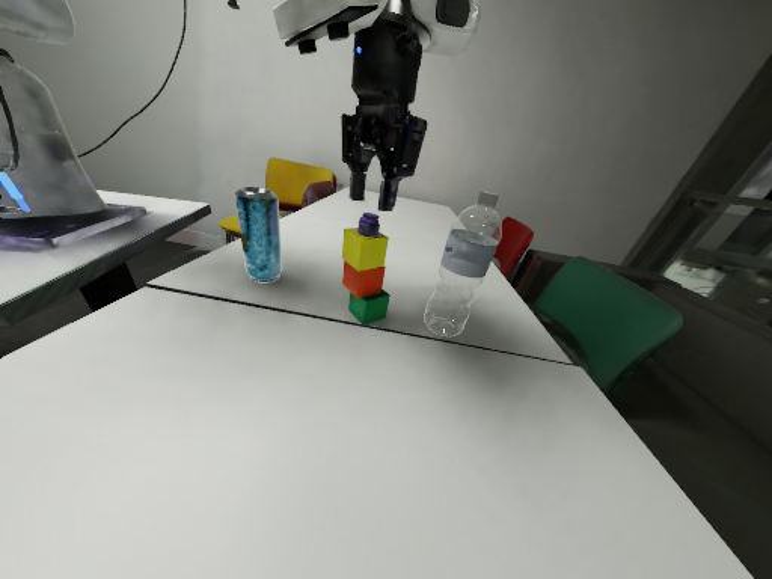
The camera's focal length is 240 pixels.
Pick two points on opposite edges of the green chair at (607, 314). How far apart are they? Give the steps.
Actual size: about 44.3 cm
Endpoints: (564, 265), (646, 359)
Size in pixels = sqrt((646 - 564)^2 + (359 - 265)^2) = 125 px
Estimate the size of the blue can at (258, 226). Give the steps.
Actual size: about 17.3 cm
Endpoints: (256, 187), (262, 283)
Size in pixels = sqrt((262 - 256)^2 + (283 - 187)^2) = 96 px
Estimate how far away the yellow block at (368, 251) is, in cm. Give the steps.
Actual size: about 6.8 cm
Endpoints: (342, 247), (385, 254)
Size in pixels = sqrt((385 - 342)^2 + (254 - 247)^2) = 44 px
Distance = focal length * actual size / size in pixels = 240 * 6.8 / 44 = 37.1 cm
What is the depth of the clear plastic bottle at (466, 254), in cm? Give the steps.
Actual size: about 22.8 cm
Endpoints: (435, 332), (491, 193)
Size in pixels = sqrt((491 - 435)^2 + (332 - 193)^2) = 150 px
Distance = focal length * actual size / size in pixels = 240 * 22.8 / 150 = 36.5 cm
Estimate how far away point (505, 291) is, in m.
0.613
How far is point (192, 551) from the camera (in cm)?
16.3
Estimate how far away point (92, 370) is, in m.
0.260
